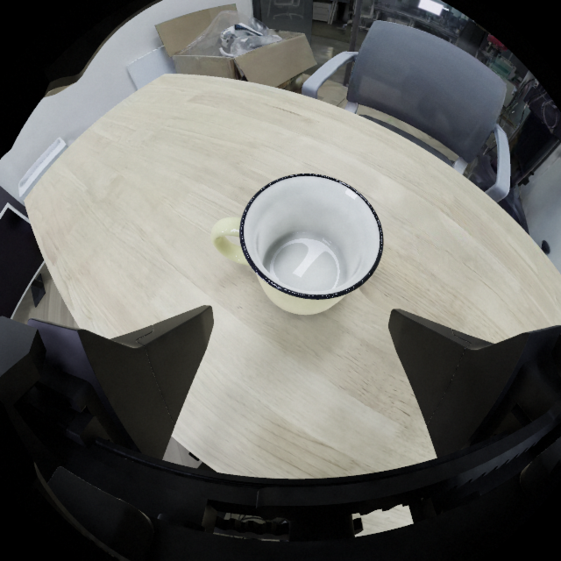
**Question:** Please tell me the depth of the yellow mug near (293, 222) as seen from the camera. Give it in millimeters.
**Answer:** It's 213 mm away.

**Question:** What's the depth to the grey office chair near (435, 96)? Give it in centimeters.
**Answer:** Close to 46.5 cm.

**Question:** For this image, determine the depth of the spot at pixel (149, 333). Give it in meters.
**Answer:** 0.068 m or so.

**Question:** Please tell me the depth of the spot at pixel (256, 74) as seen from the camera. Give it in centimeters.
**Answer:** It's 94.2 cm away.

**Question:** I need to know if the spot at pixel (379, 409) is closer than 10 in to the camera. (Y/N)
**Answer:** Y.

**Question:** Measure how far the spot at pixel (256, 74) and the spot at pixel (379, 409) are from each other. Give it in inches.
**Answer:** Looks like 58.0 in.

